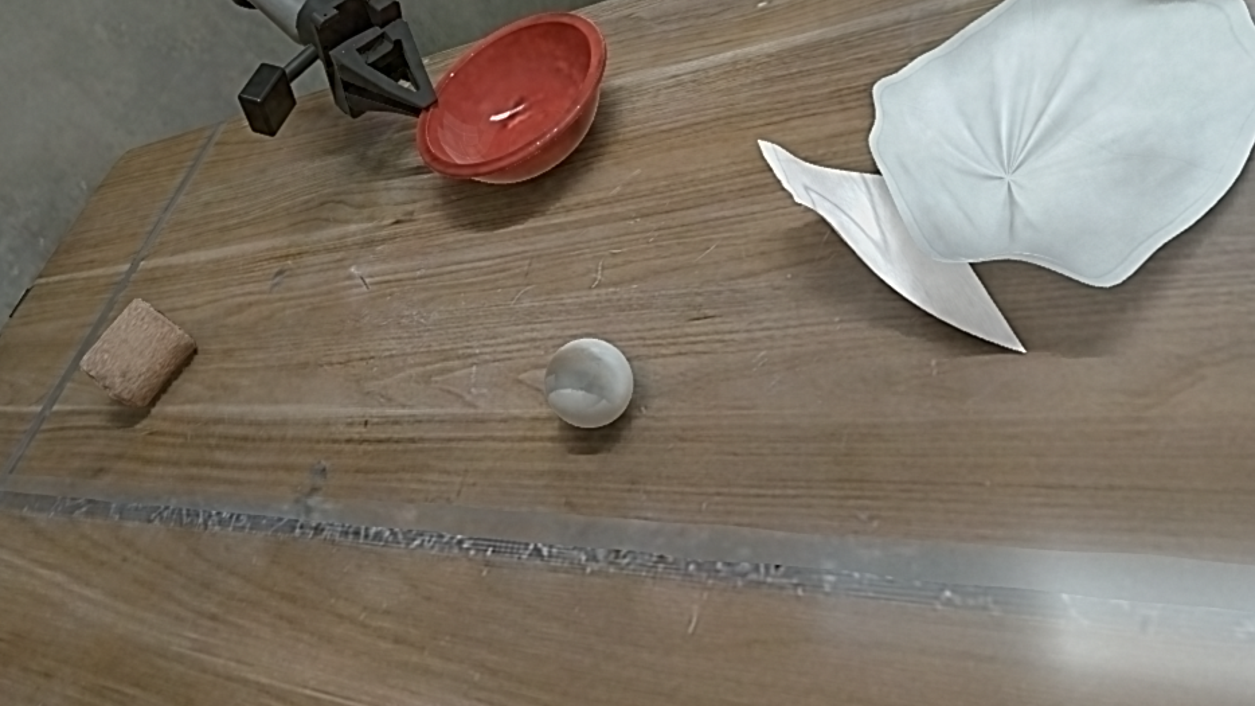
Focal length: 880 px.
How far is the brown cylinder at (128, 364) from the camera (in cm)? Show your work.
Real size ≈ 7.6 cm
Opposite edges: (106, 391), (168, 318)
Size in pixels = √((168 − 106)² + (391 − 318)²) = 96 px
Distance = focal length × real size ÷ size in pixels = 880 × 7.6 ÷ 96 = 69.7 cm
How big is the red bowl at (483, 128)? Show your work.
Real size ≈ 15.3 cm
Opposite edges: (433, 170), (603, 35)
Size in pixels = √((603 − 433)² + (170 − 35)²) = 217 px
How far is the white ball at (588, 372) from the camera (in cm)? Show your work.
Real size ≈ 4.7 cm
Opposite edges: (588, 338), (588, 427)
Size in pixels = 427 − 338 = 89 px
Distance = focal length × real size ÷ size in pixels = 880 × 4.7 ÷ 89 = 46.5 cm
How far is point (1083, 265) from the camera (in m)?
0.359
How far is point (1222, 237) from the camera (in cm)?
37.0
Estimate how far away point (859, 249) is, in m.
0.418
